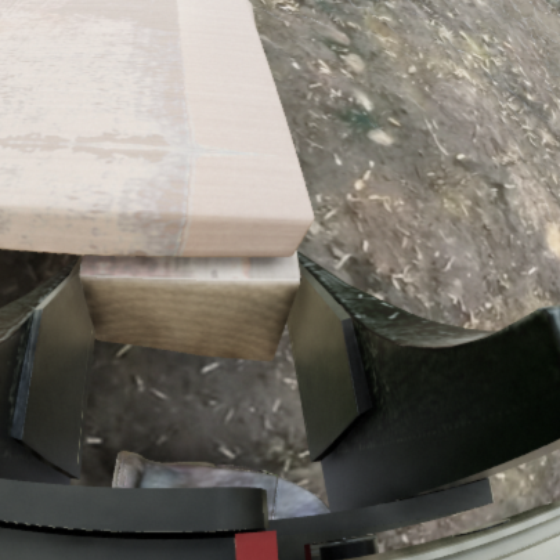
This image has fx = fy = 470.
estimated depth of point [173, 181]: 11.3 centimetres
point [491, 278] → point [409, 180] length: 8.0 centimetres
point [64, 340] depth from viewpoint: 10.4 centimetres
